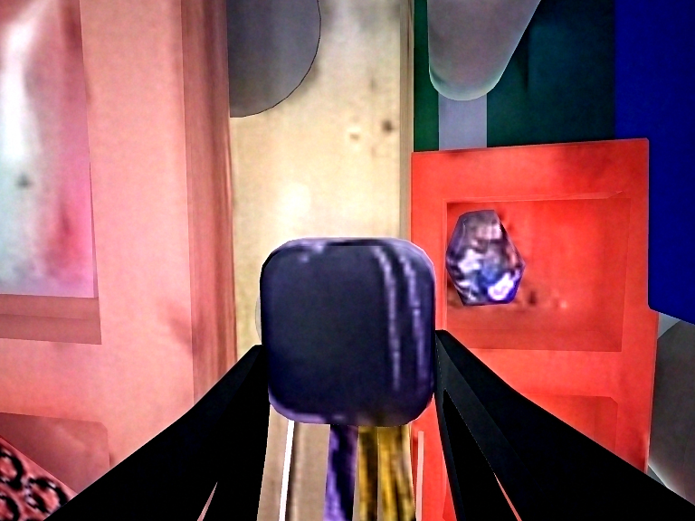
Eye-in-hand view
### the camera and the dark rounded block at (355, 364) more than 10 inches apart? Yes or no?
No.

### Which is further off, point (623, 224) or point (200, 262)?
Point (623, 224).

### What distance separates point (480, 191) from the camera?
6.1 inches.

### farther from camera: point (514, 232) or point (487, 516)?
Point (514, 232).

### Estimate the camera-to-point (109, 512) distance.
2.2 inches.

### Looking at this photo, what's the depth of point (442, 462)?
6.7 inches.

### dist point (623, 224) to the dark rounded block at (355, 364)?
4.3 inches.

